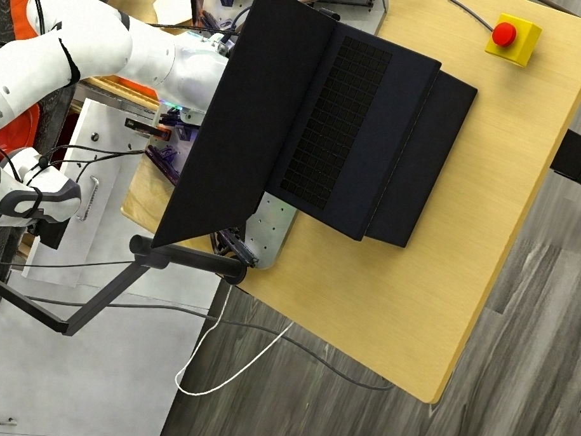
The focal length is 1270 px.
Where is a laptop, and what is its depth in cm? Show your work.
Position in the image: (340, 100)
Endpoints: (205, 114), (384, 190)
Size in the image = √((384 - 205)² + (190 - 114)²) = 194 px
Real size ≈ 32.1 cm
Distance = focal length × real size / size in the image = 1270 × 32.1 / 194 = 210.1 cm
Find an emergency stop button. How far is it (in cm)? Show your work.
Position in the image: (515, 47)
Endpoints: (504, 60), (522, 19)
Size in the image = √((522 - 504)² + (60 - 19)²) = 45 px
Real size ≈ 7.1 cm
Distance = focal length × real size / size in the image = 1270 × 7.1 / 45 = 200.4 cm
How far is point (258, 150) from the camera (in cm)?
219.9
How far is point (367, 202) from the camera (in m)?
2.097
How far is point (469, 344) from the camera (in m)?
3.146
